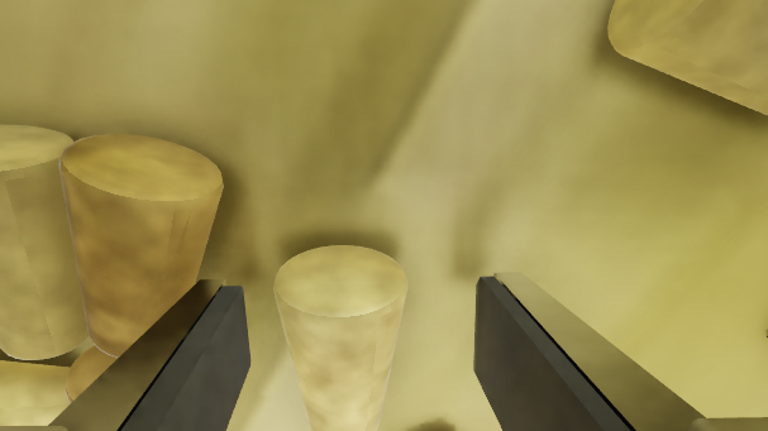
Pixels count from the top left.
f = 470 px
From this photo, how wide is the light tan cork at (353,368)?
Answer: 1.9 cm
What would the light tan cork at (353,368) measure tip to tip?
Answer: 3.8 cm
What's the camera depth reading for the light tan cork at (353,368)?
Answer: 7.9 cm
